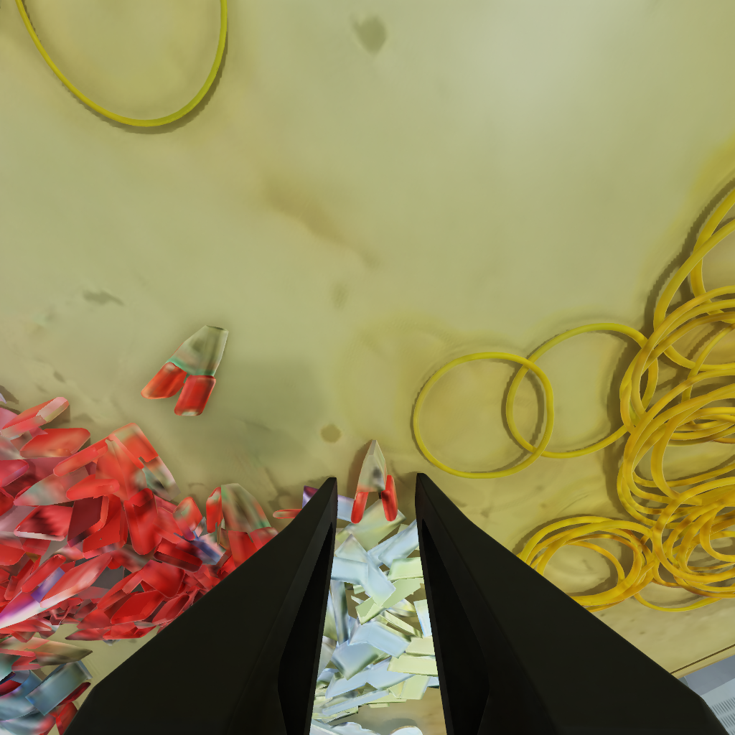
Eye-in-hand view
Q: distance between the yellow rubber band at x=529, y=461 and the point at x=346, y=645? Around 12 centimeters
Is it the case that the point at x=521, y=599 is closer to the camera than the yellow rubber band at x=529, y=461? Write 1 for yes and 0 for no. 1
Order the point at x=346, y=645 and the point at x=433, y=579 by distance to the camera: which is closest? The point at x=433, y=579
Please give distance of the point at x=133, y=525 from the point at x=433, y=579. Around 10 centimeters
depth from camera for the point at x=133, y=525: Around 10 centimeters
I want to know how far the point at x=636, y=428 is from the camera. Around 9 centimeters
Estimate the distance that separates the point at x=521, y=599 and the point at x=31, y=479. Around 16 centimeters
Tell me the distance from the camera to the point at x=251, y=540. Around 11 centimeters
